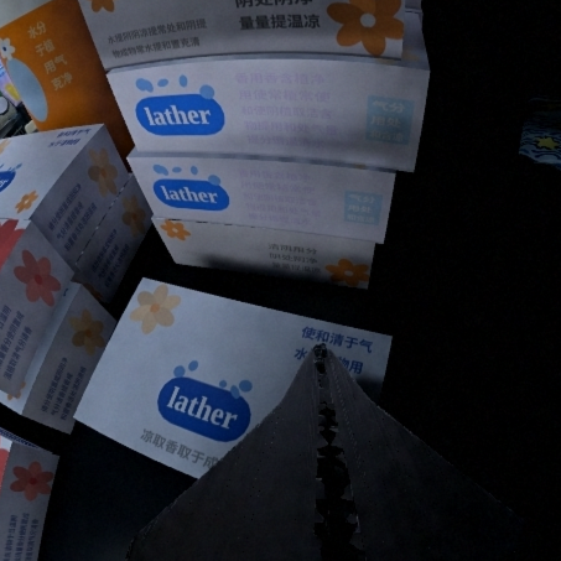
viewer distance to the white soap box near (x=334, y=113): 0.095 metres
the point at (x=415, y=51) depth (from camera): 0.083 metres
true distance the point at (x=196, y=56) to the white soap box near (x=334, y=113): 0.045 metres
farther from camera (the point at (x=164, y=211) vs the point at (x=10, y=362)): the point at (x=164, y=211)
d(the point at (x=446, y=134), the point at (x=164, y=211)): 0.195 metres
